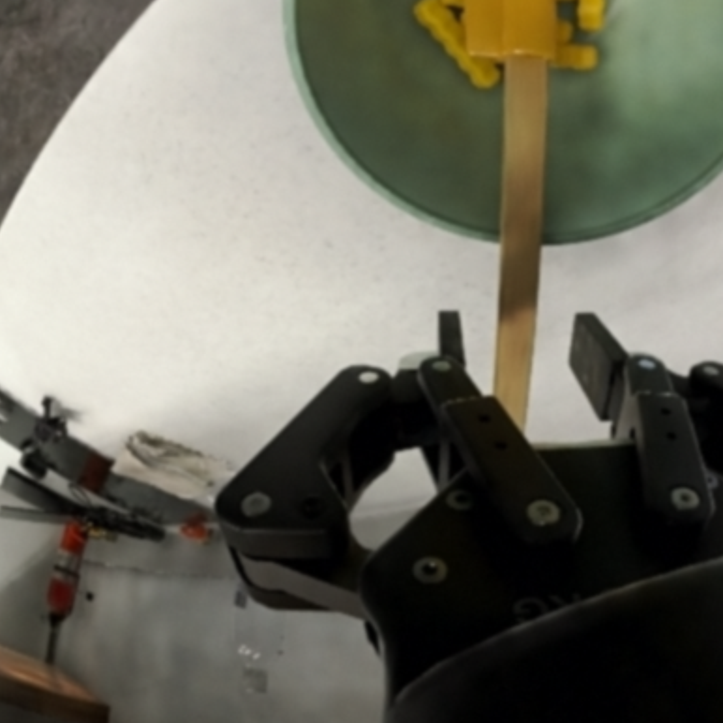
The extinguisher at (70,549) to pixel (369,639), how far in m? Just the number.
1.526
Given 0.5 m, is the beige folded cloth at (133,461) nearer the camera than that? Reply YES or NO.
NO.
between pixel (615,604) and pixel (175,381) which is further from camera
pixel (175,381)
How far is the extinguisher at (70,549) from where the picture was taken in m? Just the number.
1.199
Is it pixel (369,639) or pixel (433,324) that's farther from the camera?
pixel (433,324)
Between pixel (407,531) and the beige folded cloth at (133,461), what's the distance in m? Just the number.
0.656
